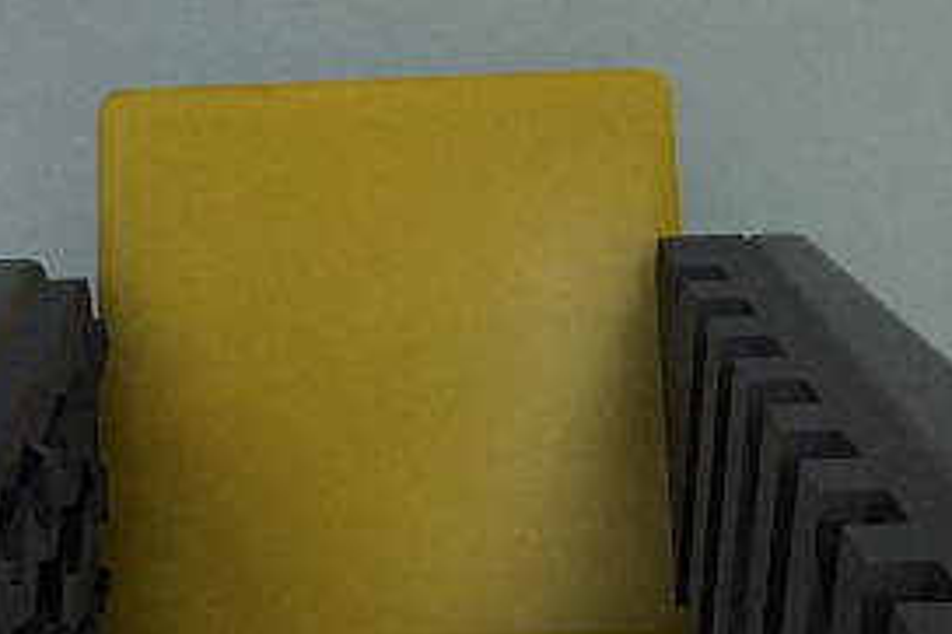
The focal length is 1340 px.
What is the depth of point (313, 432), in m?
0.06
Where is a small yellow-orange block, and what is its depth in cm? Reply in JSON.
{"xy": [271, 432], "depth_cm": 6.4}
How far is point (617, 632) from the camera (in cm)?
6.2
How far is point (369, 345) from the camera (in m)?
0.06
